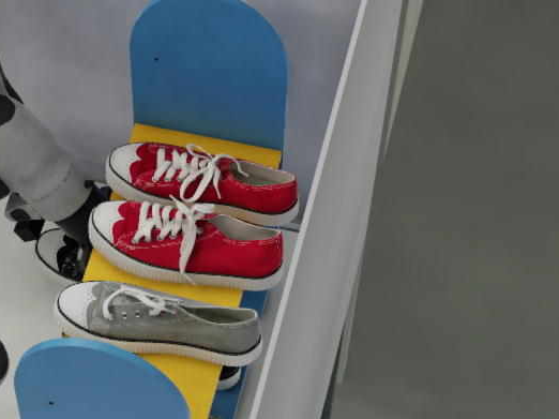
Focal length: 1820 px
Input: Need depth of the grey shoe at (91, 311) from the camera.
A) 18.0 ft
B) 7.2 ft
C) 11.4 ft
Output: B) 7.2 ft
Input: the red shoe at (133, 247), width
A) 0.3 ft
B) 0.5 ft
Output: A) 0.3 ft
Input: The length of the red shoe at (133, 247) is what?
A) 0.8 ft
B) 1.5 ft
Output: A) 0.8 ft
Input: What's the camera's distance to the red shoe at (133, 247)?
A) 7.4 ft
B) 32.7 ft
C) 19.9 ft
D) 12.1 ft
Output: A) 7.4 ft
